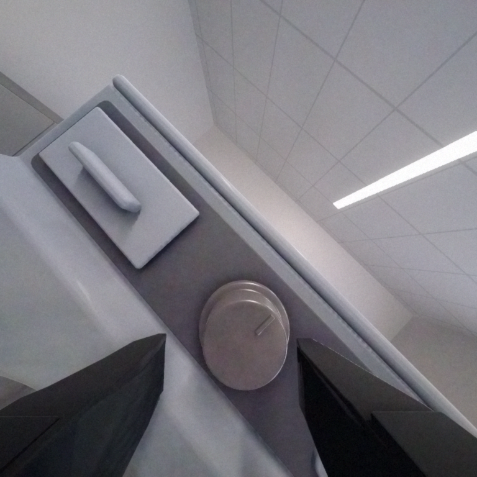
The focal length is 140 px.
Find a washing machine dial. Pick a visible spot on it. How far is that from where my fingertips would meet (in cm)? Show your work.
Where the fingertips would meet: at (229, 354), depth: about 6.0 cm
Washing machine dial: at (234, 336), depth: about 6.3 cm
Forward = object depth - fingertip depth = 6.3 - 6.0 = 0.3 cm
Right of the fingertips: about 0.2 cm
Down from the fingertips: about -0.7 cm
Distance = sqrt(forward^2 + right^2 + down^2) = sqrt(0.3^2 + 0.2^2 + (-0.7)^2) = 0.8 cm
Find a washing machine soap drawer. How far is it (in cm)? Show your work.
Pixel: (134, 192)
Edges: (88, 212), (147, 157)
Size in pixels = sqrt((147 - 88)^2 + (212 - 157)^2) = 81 px
Physical size: about 4.9 cm
Distance from the camera = focal length * physical size / size in pixels = 140 * 4.9 / 81 = 8.5 cm
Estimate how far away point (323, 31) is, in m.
1.051
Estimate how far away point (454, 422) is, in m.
0.024
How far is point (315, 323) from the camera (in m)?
0.080
